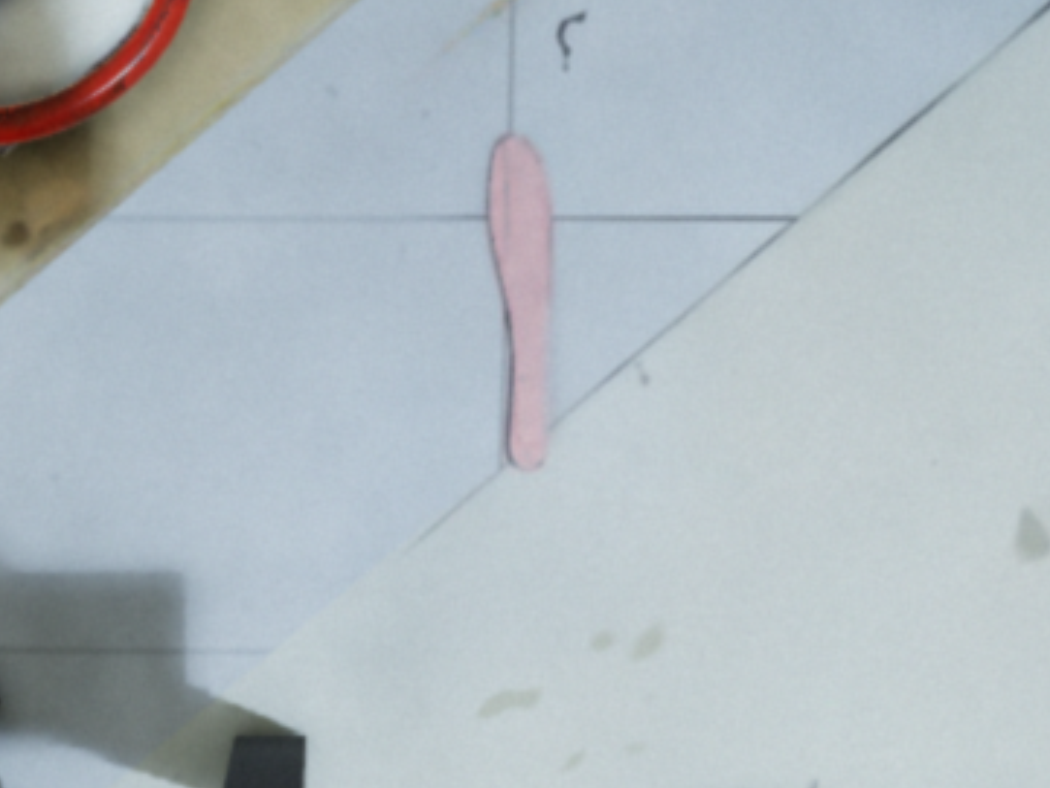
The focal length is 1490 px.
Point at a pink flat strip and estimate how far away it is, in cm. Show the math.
Location: (513, 173)
Opposite edges: (510, 139), (528, 441)
Apparent span = sqrt((528 - 510)**2 + (441 - 139)**2) = 303 px
True span ~ 21.0 cm
Distance from the camera = focal length * true span / apparent span = 1490 * 21.0 / 303 = 103.3 cm
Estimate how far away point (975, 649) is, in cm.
107.4
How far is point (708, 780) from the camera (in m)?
1.09
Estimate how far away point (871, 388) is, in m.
1.05
